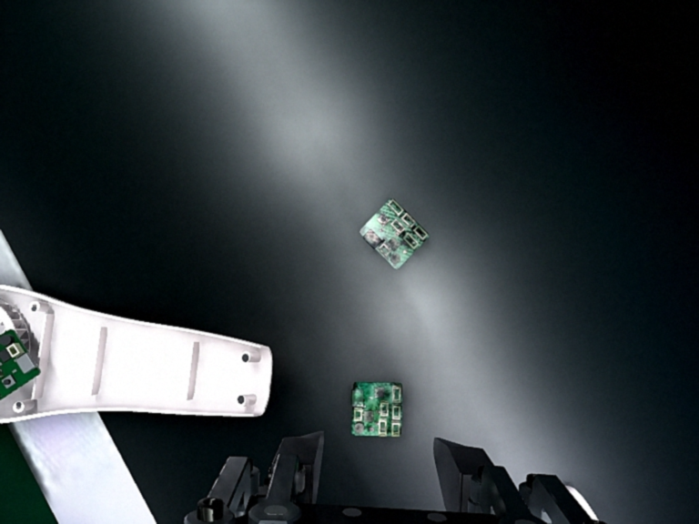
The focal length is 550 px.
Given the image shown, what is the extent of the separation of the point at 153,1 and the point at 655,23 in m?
0.237

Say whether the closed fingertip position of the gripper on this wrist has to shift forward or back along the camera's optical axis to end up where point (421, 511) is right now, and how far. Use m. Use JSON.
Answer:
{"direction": "back", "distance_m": 0.092}

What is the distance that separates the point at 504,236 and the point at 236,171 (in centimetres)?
13.0

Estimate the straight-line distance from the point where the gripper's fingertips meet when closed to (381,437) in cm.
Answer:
3.3

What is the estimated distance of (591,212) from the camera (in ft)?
0.838

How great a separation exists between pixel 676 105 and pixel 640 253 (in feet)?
0.232

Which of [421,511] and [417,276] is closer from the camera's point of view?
[421,511]

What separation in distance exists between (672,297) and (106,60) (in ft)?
0.948

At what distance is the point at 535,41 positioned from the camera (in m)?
0.258

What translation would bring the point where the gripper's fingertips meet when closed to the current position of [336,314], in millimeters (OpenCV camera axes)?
(-18, -49, 33)

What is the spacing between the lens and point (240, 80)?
10.29 inches

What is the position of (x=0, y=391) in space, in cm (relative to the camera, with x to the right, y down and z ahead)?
(-15.2, 5.7, 23.9)

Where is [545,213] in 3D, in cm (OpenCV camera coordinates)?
(9.1, -2.3, 25.6)

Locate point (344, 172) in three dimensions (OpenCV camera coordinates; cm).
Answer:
(-0.2, -4.2, 25.9)

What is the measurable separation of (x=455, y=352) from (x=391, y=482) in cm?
6.7

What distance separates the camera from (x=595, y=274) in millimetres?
255

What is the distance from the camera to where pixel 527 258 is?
256 millimetres

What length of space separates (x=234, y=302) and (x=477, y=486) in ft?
0.475

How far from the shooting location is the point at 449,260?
0.257 m

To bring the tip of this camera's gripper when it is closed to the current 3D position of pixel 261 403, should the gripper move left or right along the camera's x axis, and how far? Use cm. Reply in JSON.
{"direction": "left", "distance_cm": 4.8}

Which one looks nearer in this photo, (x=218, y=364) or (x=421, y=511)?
(x=421, y=511)

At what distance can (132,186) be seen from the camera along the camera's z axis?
0.262 metres

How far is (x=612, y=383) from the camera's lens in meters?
0.253

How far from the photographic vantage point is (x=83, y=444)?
25.9 centimetres
